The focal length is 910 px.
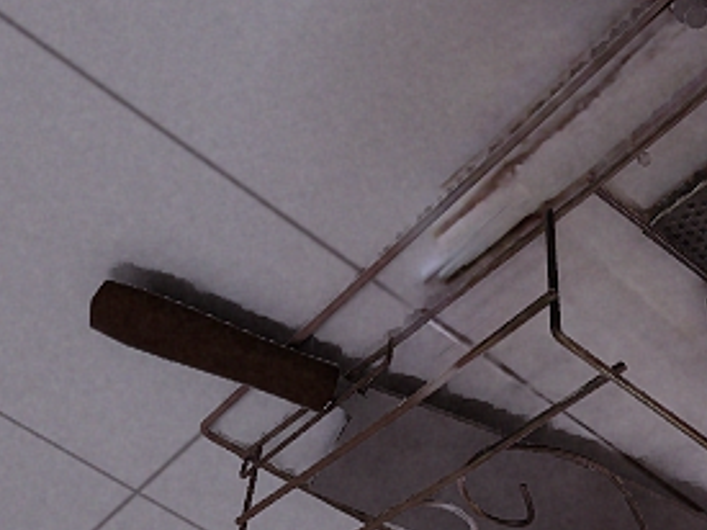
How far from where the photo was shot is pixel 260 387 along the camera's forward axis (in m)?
0.39

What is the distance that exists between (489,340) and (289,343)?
4.35 inches

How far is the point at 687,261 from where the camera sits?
0.34m

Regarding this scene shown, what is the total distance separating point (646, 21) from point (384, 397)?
0.18 meters

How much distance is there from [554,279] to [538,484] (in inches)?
5.49

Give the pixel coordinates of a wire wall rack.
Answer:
(690, 11)

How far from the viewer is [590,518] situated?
1.358 ft

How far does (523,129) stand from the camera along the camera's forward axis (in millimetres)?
315

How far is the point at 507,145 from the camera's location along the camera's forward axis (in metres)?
0.32

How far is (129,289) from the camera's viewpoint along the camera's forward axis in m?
0.37

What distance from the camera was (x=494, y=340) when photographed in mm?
312

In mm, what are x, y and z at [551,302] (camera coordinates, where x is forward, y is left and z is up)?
(297, -64, -12)

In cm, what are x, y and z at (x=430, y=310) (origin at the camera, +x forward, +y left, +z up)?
(36.8, -3.1, -1.9)

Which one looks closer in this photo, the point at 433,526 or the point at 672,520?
the point at 672,520

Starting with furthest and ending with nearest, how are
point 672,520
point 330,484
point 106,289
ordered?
point 330,484, point 672,520, point 106,289

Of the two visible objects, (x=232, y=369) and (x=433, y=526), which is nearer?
(x=232, y=369)

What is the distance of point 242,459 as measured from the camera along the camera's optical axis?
446 mm
